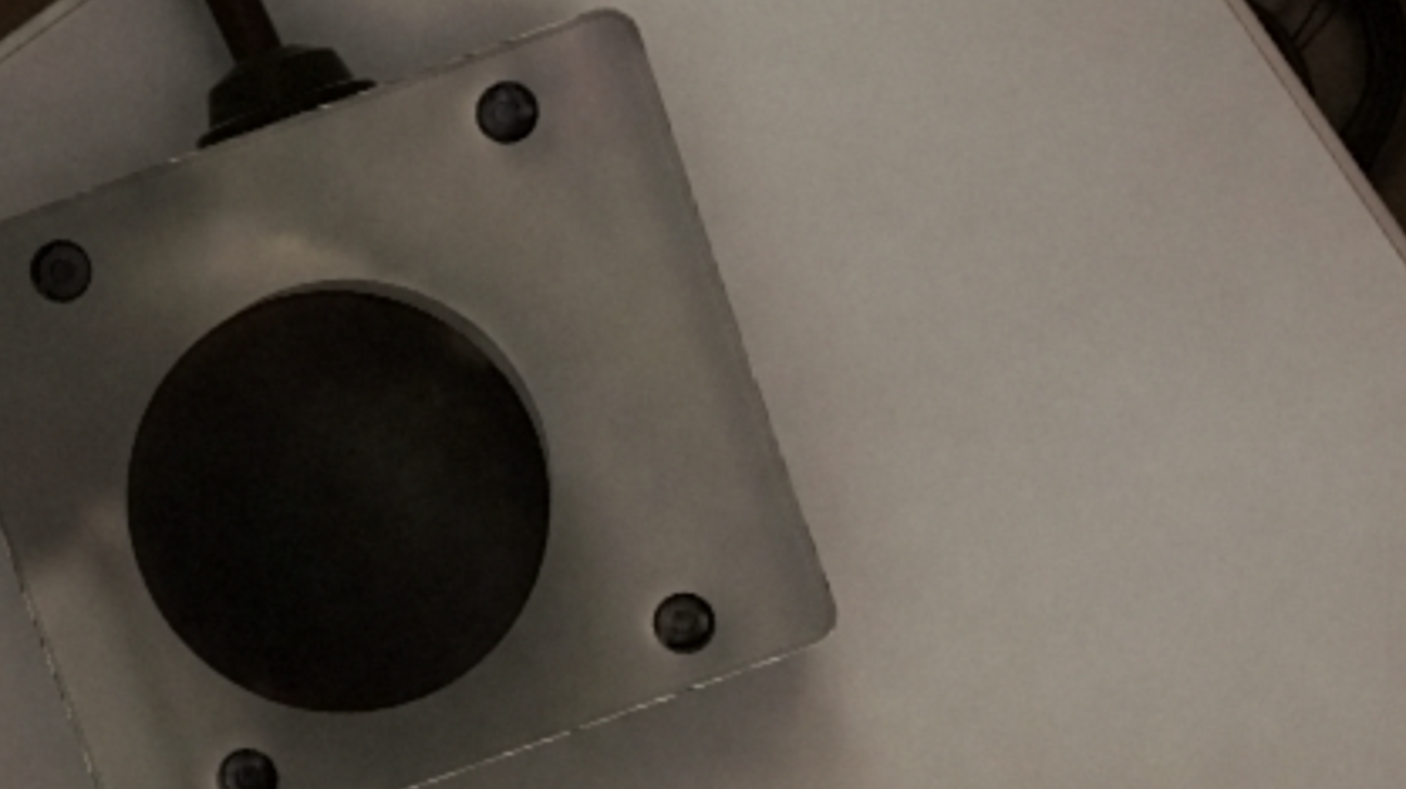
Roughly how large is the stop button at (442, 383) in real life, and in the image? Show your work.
Actual span ≈ 8.0 cm
Opposite edges: (3, 540), (723, 283)
Span in pixels = √((723 − 3)² + (540 − 283)²) = 764 px
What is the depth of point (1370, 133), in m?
1.03
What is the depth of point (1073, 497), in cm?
31.5
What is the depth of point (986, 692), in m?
0.32
